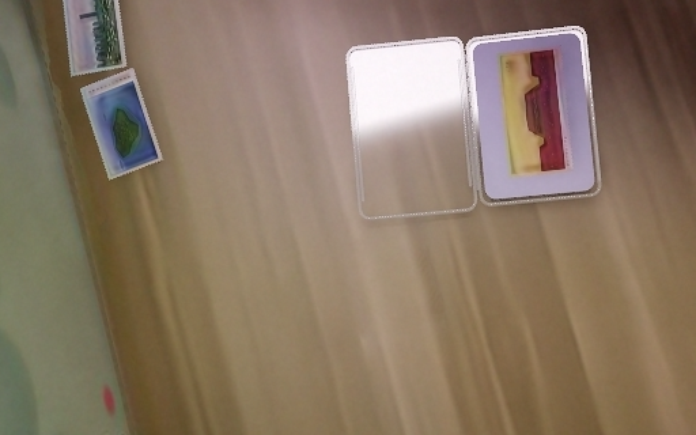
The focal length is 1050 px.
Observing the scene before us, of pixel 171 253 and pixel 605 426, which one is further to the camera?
pixel 171 253

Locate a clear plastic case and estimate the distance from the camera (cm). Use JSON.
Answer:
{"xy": [390, 109], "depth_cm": 51.2}

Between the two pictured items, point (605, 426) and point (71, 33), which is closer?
point (605, 426)

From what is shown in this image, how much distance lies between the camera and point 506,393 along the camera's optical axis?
49.8cm

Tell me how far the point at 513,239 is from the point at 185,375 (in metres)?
0.175

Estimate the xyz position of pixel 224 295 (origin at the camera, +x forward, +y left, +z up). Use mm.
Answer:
(522, 61, -39)

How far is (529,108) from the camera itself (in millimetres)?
499

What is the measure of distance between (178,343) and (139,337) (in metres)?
0.021

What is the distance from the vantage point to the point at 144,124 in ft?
1.747

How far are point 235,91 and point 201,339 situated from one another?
0.125m

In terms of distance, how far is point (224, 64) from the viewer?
530 millimetres

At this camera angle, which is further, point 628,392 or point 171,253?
point 171,253

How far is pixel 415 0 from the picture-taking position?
1.700 feet

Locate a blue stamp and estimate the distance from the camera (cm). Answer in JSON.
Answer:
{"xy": [133, 137], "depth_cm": 53.3}

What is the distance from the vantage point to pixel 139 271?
529mm

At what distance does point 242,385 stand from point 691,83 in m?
0.260

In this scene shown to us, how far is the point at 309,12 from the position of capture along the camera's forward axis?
526 mm

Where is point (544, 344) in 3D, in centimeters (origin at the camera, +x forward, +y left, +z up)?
(49.7, -9.3, -6.0)

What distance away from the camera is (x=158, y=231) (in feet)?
1.736
